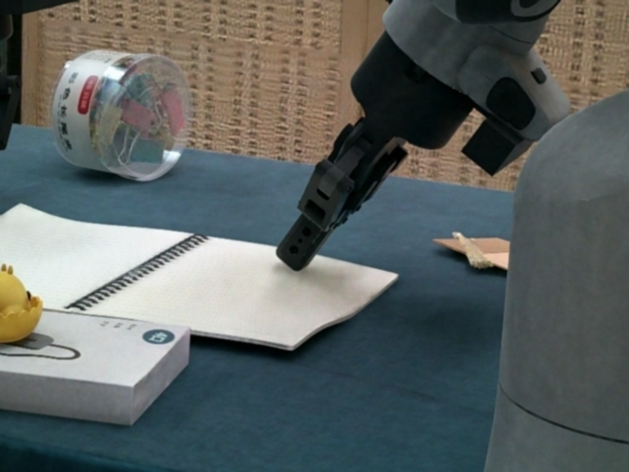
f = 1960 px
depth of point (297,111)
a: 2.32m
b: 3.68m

a: 2.32m

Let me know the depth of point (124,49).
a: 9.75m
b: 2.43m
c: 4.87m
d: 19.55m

b: 2.43m

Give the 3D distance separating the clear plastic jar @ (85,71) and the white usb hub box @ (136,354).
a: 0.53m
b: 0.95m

a: 0.53m

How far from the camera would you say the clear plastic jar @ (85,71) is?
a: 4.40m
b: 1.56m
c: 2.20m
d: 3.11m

b: 1.56m

